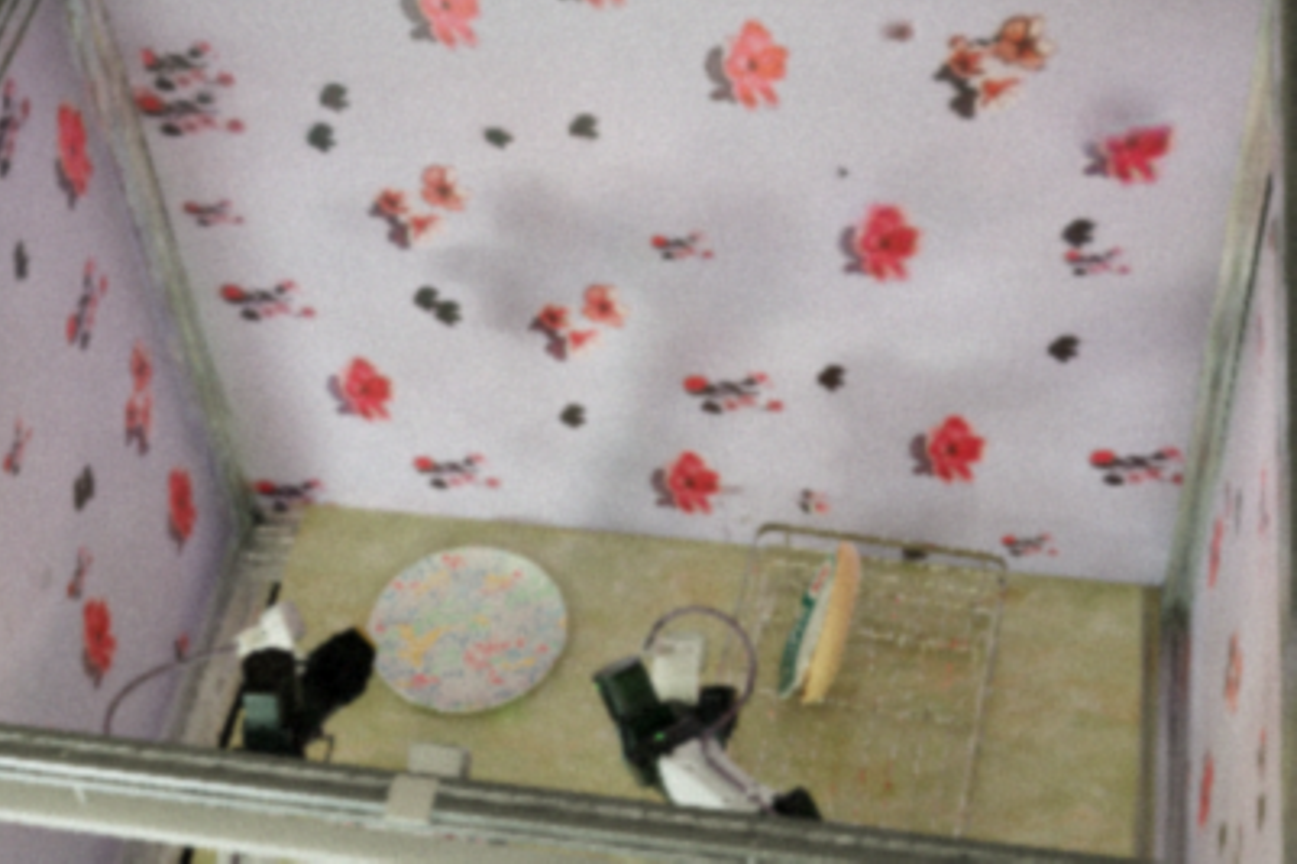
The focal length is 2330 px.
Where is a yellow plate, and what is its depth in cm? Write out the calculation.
Position in the image: (826, 652)
Endpoints: (816, 698), (853, 548)
Apparent span = sqrt((853 - 816)^2 + (698 - 548)^2) = 154 px
True span ≈ 17.8 cm
Distance from the camera = focal length * true span / apparent span = 2330 * 17.8 / 154 = 269.3 cm
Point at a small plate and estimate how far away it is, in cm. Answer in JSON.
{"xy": [819, 609], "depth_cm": 279.5}
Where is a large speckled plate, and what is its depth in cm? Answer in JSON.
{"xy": [447, 658], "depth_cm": 289.9}
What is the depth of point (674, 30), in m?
2.375
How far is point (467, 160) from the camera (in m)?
2.576
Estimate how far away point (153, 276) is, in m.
2.763
